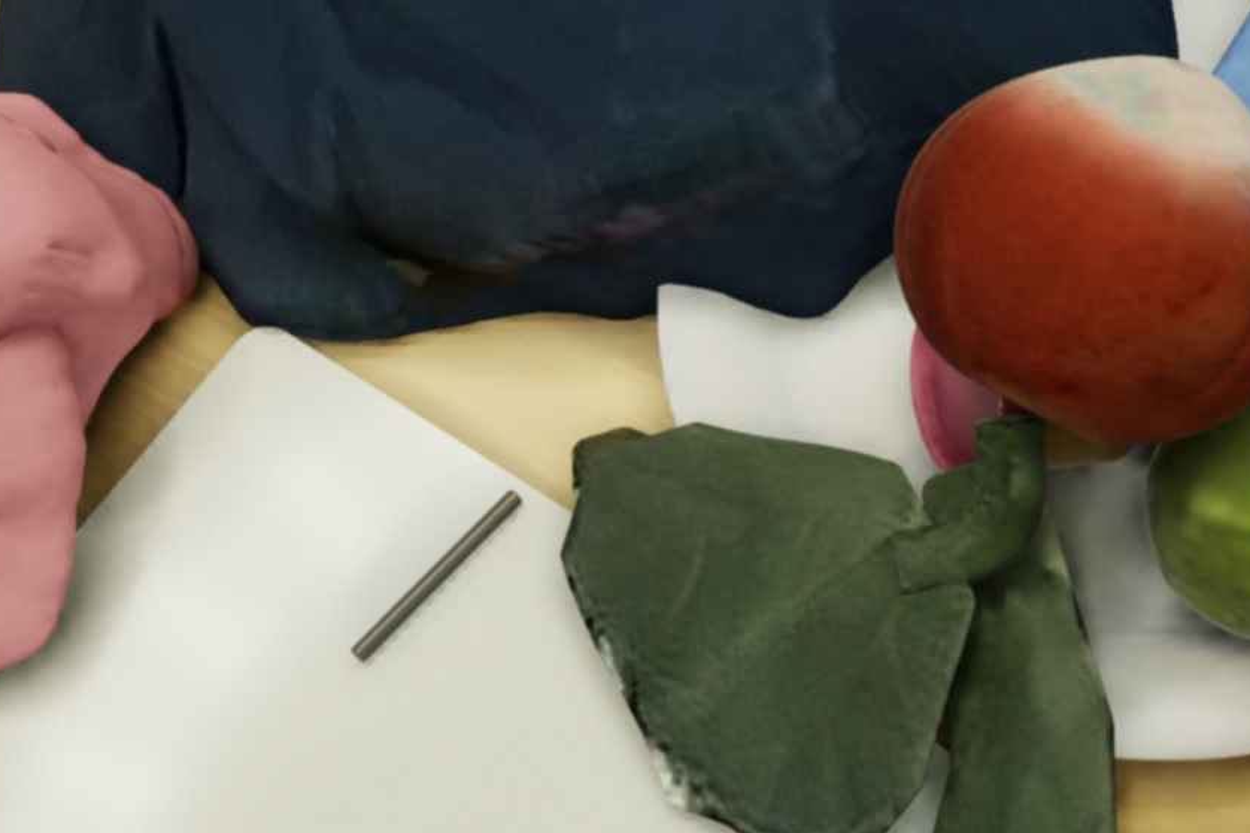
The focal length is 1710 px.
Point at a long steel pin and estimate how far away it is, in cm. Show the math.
Location: (406, 605)
Endpoints: (355, 656), (518, 494)
Span in pixels = sqrt((518 - 355)^2 + (656 - 494)^2) = 230 px
True span ≈ 5.7 cm
Depth = focal length * true span / span in pixels = 1710 * 5.7 / 230 = 42.4 cm
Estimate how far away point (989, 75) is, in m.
0.420
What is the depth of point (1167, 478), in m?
0.394
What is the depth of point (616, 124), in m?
0.414
